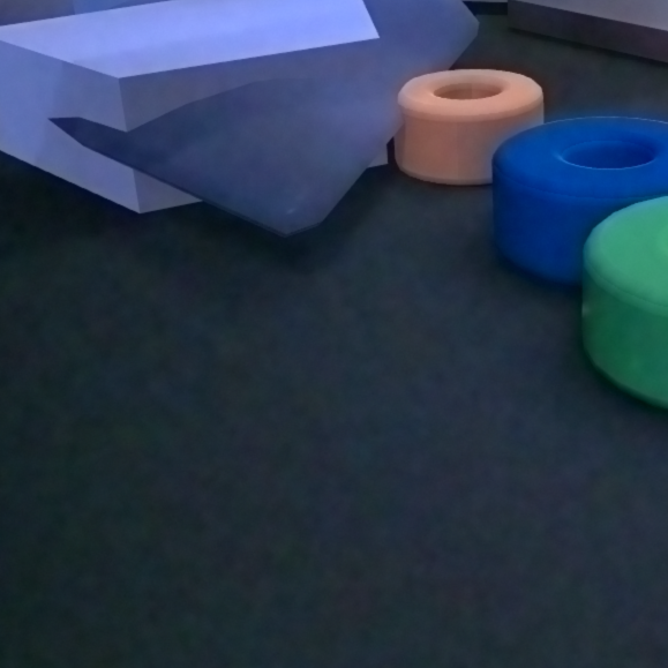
the depth at the surface at x=516, y=14 (cm)? Answer in JSON.
Answer:
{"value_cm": 30.9}
the depth at the surface at x=607, y=339 (cm)? Answer in JSON.
Answer:
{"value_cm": 14.1}
the depth at the surface at x=665, y=292 (cm)? Answer in JSON.
Answer:
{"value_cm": 13.2}
the depth at the surface at x=630, y=372 (cm)? Answer in JSON.
Answer:
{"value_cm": 13.9}
the depth at the surface at x=550, y=180 (cm)? Answer in JSON.
Answer:
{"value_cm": 16.4}
the depth at the surface at x=614, y=205 (cm)? Answer in JSON.
Answer:
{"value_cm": 16.0}
I want to know how far the surface at x=603, y=197 is from the camera. Answer in cm. Answer in JSON.
Answer:
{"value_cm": 16.0}
